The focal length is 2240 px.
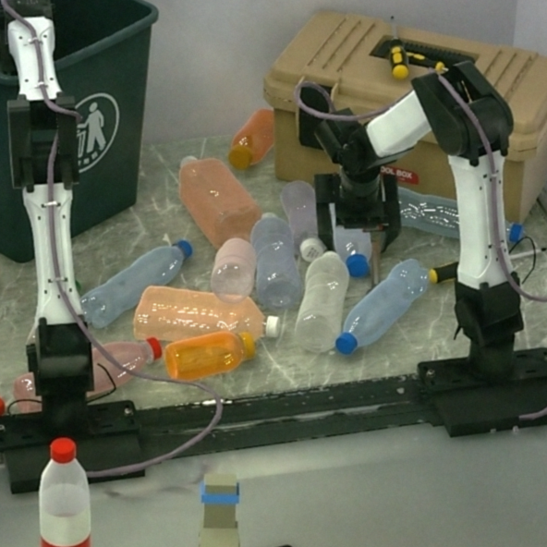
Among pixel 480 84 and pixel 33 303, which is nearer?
pixel 480 84

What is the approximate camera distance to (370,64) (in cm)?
353.6

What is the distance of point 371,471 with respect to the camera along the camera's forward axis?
9.975 feet

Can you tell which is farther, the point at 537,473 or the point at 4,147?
the point at 4,147

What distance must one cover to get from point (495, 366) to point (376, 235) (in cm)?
44.7

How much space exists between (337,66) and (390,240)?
0.303m

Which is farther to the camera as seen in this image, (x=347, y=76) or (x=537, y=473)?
(x=347, y=76)

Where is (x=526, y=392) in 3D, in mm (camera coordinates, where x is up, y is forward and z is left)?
(-167, 3159, -356)

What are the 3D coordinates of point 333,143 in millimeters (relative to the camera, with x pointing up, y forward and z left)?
(192, 3321, -88)

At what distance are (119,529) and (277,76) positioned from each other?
2.982 ft

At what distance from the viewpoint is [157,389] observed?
10.445ft

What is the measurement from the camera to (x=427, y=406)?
316.1 cm

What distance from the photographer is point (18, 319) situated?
3.315m

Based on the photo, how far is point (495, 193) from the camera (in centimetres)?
305.4

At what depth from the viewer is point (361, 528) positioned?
2.948 meters

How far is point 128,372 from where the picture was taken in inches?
118.85

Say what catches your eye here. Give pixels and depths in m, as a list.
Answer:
- empty blue plastic bottle [370,309]: 3.261 m
- small orange plastic bottle [256,136]: 3.663 m
- clear plastic bottle [319,304]: 3.254 m

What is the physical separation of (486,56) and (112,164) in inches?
24.47
